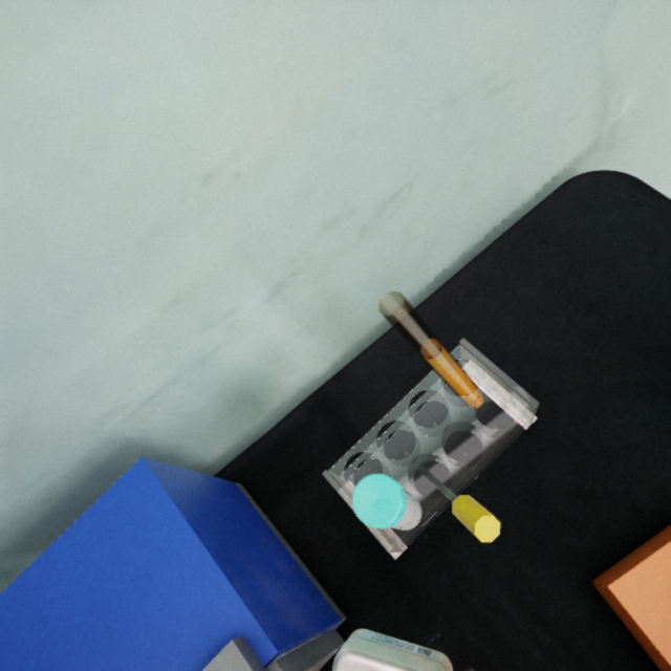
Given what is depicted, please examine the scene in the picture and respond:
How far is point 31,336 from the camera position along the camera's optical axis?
0.273m

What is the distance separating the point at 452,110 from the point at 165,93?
209 millimetres

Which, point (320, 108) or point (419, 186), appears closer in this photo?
point (320, 108)

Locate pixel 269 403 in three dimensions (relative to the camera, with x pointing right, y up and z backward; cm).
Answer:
(-6.3, -6.5, -50.7)

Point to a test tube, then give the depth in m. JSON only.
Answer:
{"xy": [424, 336], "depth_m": 0.352}

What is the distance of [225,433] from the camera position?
1.620 ft

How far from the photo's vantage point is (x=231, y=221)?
30.4cm

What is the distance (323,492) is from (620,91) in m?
0.468

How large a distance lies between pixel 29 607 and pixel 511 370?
16.01 inches

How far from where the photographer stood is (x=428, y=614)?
0.426m

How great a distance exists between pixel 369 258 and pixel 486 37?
173 mm

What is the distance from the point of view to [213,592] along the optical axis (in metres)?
0.311

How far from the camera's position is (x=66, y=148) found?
21.7 cm

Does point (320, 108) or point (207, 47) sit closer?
point (207, 47)

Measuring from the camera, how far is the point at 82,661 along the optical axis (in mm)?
316

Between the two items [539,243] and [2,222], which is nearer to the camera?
[2,222]

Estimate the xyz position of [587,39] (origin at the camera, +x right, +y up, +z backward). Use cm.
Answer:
(19.2, 22.5, -40.3)

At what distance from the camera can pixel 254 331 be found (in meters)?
0.401
